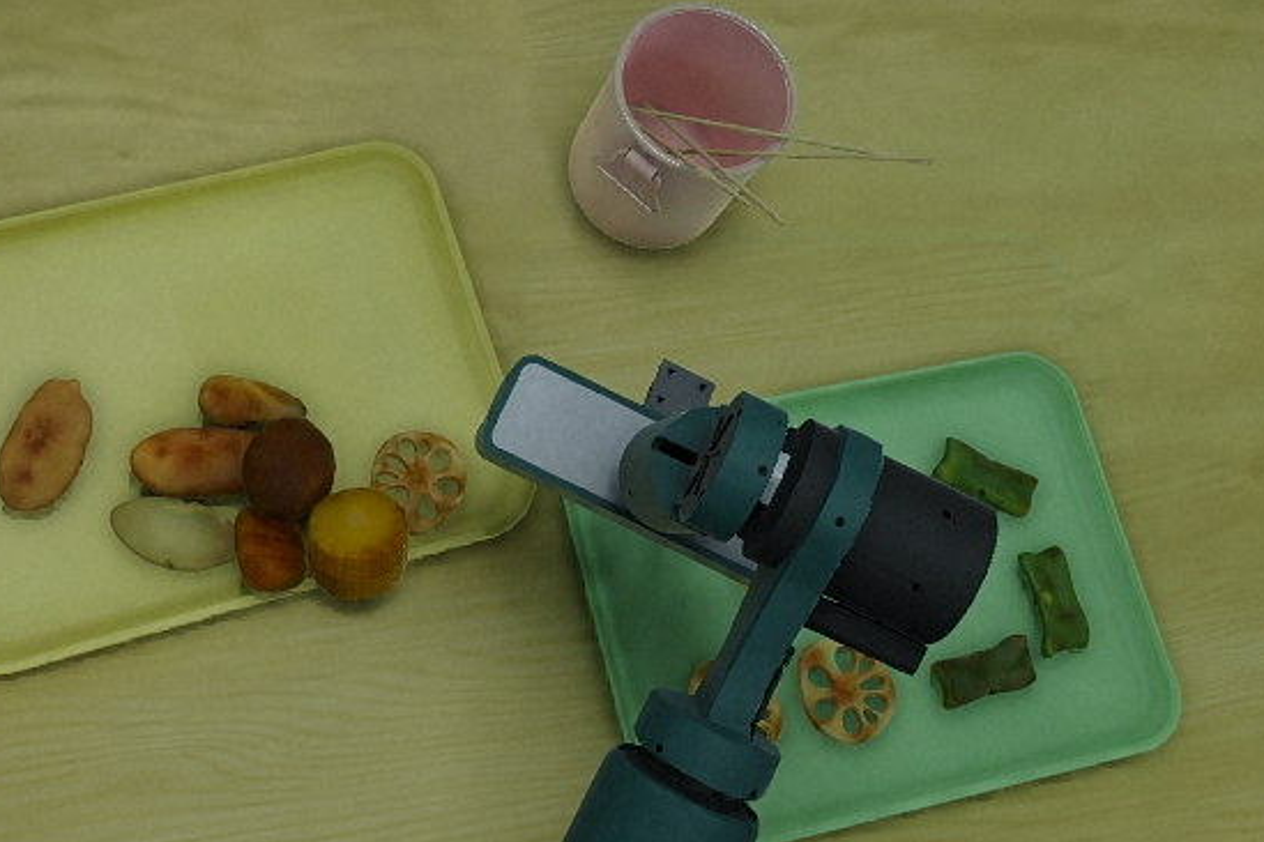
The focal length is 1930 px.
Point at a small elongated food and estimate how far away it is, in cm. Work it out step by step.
Location: (212, 399)
Opposite edges: (198, 400), (299, 400)
Apparent size = 299 − 198 = 101 px
Actual size ≈ 5.1 cm
Distance from the camera = focal length × actual size / apparent size = 1930 × 5.1 / 101 = 97.5 cm
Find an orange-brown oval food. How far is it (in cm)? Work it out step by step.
Location: (51, 429)
Opposite edges: (14, 510), (78, 382)
Apparent size = √((78 − 14)² + (510 − 382)²) = 143 px
Actual size ≈ 7.0 cm
Distance from the camera = focal length × actual size / apparent size = 1930 × 7.0 / 143 = 94.5 cm
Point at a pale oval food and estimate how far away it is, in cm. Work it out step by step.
Location: (148, 527)
Opposite edges: (173, 497), (173, 570)
Apparent size = 570 − 497 = 73 px
Actual size ≈ 3.6 cm
Distance from the camera = focal length × actual size / apparent size = 1930 × 3.6 / 73 = 95.2 cm
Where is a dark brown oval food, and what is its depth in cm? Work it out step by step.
Location: (277, 472)
Opposite edges: (288, 416), (288, 519)
Apparent size = 519 − 416 = 103 px
Actual size ≈ 5.1 cm
Distance from the camera = focal length × actual size / apparent size = 1930 × 5.1 / 103 = 95.6 cm
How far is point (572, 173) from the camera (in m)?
1.043
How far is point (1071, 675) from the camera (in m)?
1.017
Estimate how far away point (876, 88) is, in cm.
111.8
